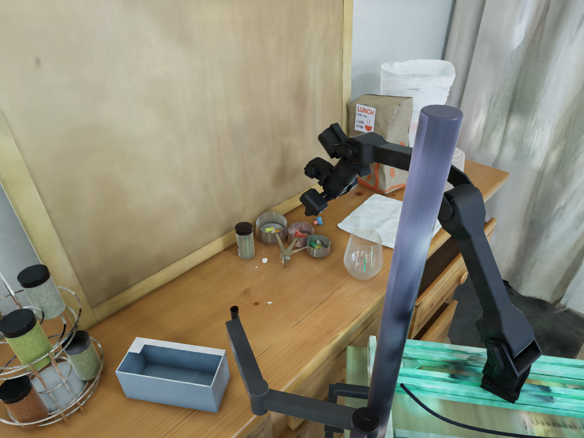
farther from camera: the wire spice rack near column 60, row 397 or the clear stemless glass near column 361, row 251?
Answer: the clear stemless glass
Depth estimate for the metal measuring cup near column 292, row 228, please. Report lengths in centimetres. Round it. Write numbers in words.
Answer: one hundred eight centimetres
Between the spot at pixel column 365, row 377 and the open box near column 189, row 379, which is nearer the lens?
Answer: the open box near column 189, row 379
In this picture, how far from the camera is the spot at pixel column 539, row 145? Report lengths in centimetres. Round it. Write numbers in words.
Answer: one hundred seventy-three centimetres
Estimate the real-world distance between the spot at pixel column 365, row 377 and the clear stemless glass near column 361, row 251. Report lengths in centimetres. Round it. Write numbers in words.
Answer: twenty-seven centimetres
